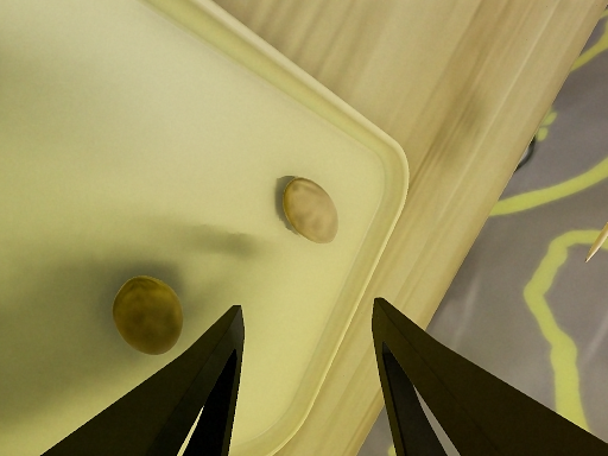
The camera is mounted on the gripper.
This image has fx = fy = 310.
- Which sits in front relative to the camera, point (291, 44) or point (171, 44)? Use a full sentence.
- The nearer to the camera, of point (291, 44) and point (171, 44), is point (171, 44).
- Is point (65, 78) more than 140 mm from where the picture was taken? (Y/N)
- N.
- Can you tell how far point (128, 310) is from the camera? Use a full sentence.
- Point (128, 310) has a depth from the camera of 110 mm.
